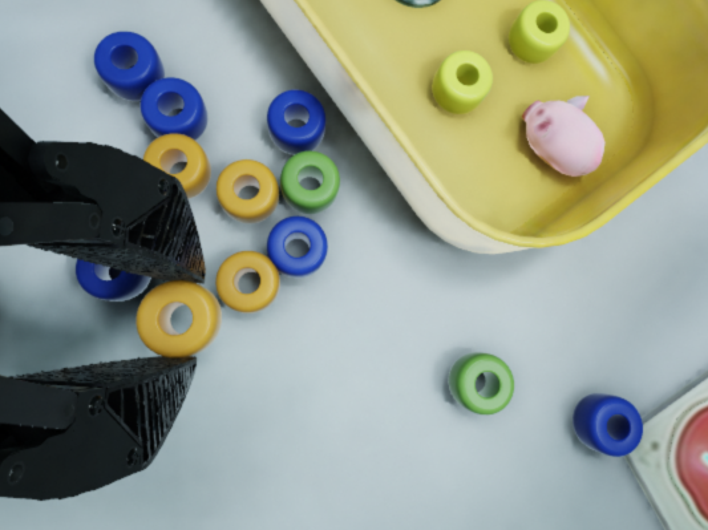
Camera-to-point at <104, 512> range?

23.1 cm

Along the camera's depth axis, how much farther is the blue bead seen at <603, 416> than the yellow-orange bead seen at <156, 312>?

5.5 cm

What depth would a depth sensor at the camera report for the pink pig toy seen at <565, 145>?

24.7 cm

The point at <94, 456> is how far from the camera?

12.7 cm

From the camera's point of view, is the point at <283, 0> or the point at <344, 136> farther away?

the point at <344, 136>

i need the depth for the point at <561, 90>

27.5 cm

